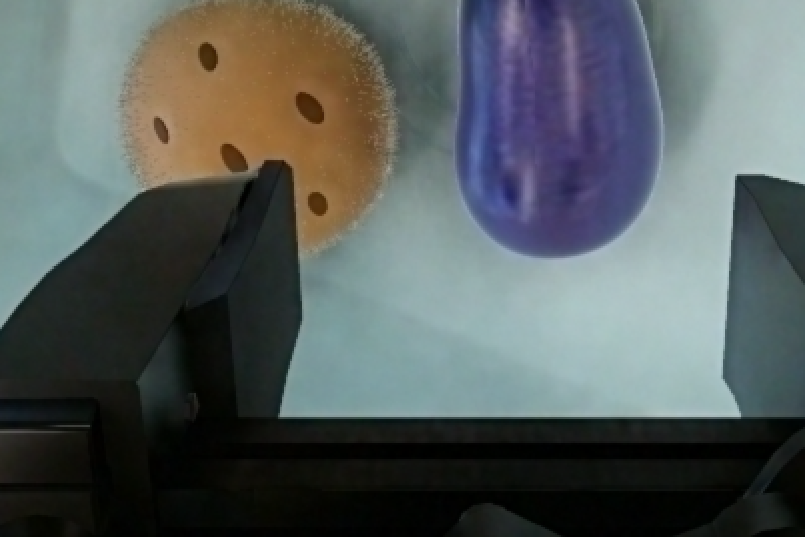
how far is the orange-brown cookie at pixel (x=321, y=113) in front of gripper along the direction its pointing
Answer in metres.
0.078
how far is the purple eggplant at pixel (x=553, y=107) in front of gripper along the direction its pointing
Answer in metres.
0.059
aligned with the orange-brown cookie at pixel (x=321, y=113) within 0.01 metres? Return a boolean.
False
